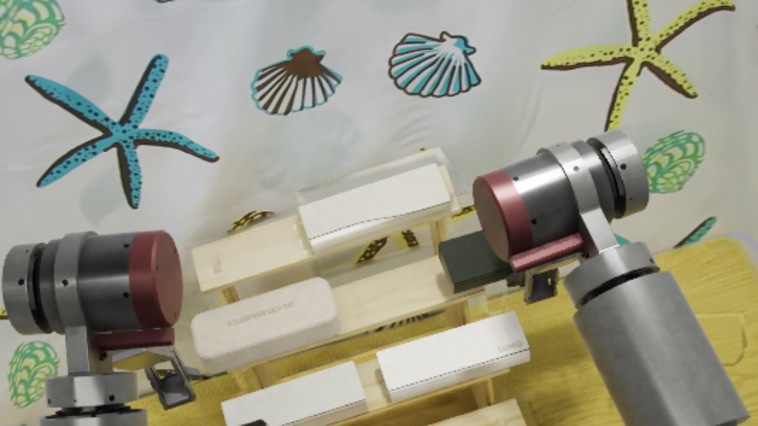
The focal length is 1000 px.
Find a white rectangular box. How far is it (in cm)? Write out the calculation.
Position in the image: (355, 208)
Edge pixels: (306, 231), (445, 186)
Size in pixels = sqrt((445 - 306)^2 + (231 - 186)^2) = 146 px
Actual size: about 15.9 cm
Distance = focal length * actual size / size in pixels = 1000 * 15.9 / 146 = 108.9 cm
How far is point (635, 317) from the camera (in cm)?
64.9
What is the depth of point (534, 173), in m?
0.696
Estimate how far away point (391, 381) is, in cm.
109.5
